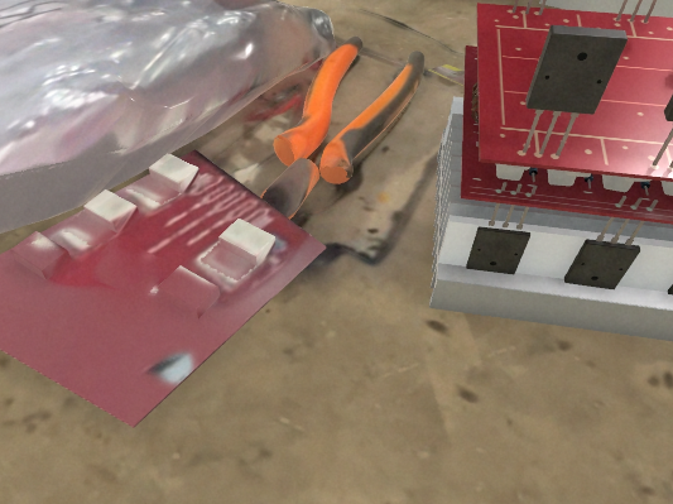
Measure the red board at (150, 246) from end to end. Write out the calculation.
True size ≈ 13.2 cm
Edge pixels: (25, 364), (228, 174)
Size in pixels = √((228 - 25)² + (364 - 174)²) = 278 px
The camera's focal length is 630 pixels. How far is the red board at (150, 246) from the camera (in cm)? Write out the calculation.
Distance = focal length · true size / size in pixels = 630 · 13.2 / 278 = 29.9 cm
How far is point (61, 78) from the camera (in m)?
0.30
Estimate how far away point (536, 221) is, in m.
0.27
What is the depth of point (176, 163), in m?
0.32
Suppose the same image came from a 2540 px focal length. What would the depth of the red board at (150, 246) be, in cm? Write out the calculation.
Distance = focal length · true size / size in pixels = 2540 · 13.2 / 278 = 120.6 cm
